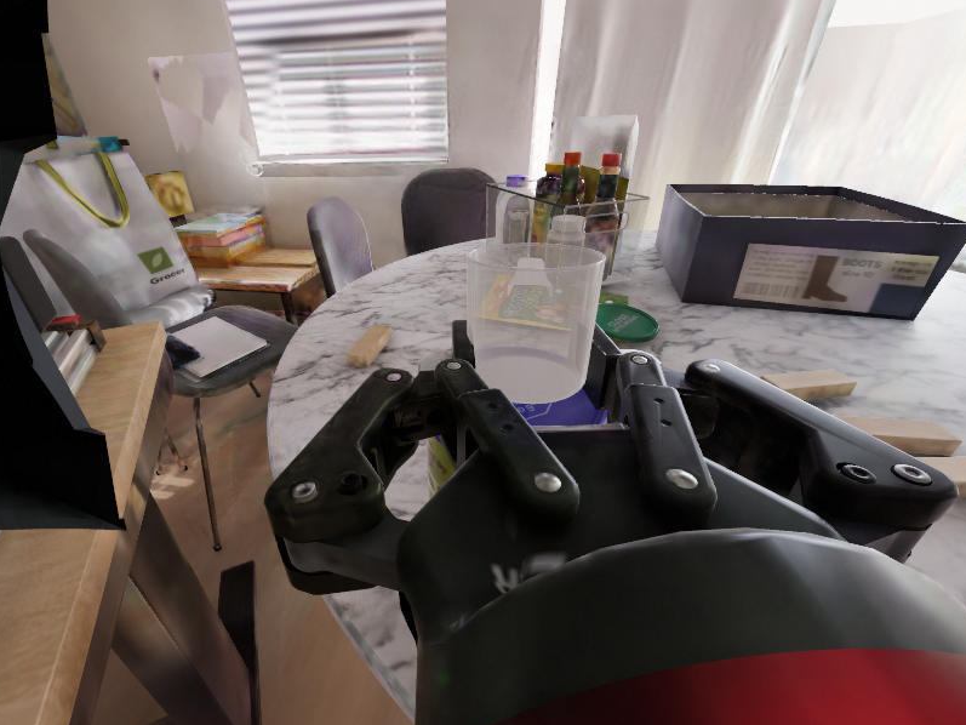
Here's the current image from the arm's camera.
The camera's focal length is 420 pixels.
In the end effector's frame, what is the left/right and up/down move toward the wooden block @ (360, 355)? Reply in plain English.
The in-plane displacement from the gripper axis to the wooden block @ (360, 355) amounts to 11.7 cm to the left and 13.4 cm down.
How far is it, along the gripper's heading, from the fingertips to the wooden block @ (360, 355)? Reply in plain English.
Along the gripper's pointing direction, the wooden block @ (360, 355) lies ahead of the fingertips by 24.0 cm.
